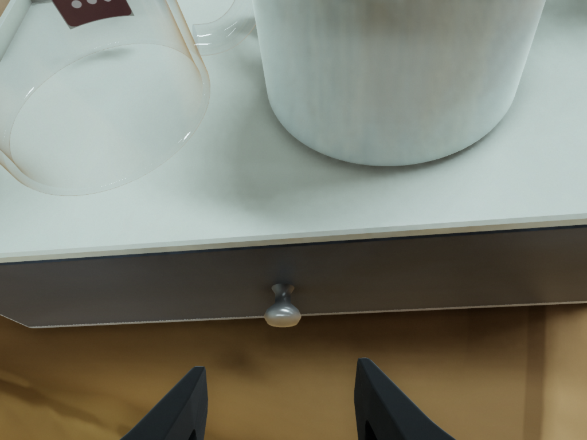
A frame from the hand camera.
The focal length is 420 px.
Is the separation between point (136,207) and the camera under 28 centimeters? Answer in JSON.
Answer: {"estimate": true}
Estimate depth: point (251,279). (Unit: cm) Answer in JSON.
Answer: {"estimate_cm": 13.7}
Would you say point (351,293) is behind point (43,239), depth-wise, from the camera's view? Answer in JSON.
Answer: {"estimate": true}
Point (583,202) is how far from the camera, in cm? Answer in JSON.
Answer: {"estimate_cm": 10.7}
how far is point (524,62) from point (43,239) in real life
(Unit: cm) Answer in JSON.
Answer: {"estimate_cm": 14.3}
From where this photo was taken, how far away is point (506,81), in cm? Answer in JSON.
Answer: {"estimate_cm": 10.6}
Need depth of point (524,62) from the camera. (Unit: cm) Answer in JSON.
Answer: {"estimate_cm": 11.0}
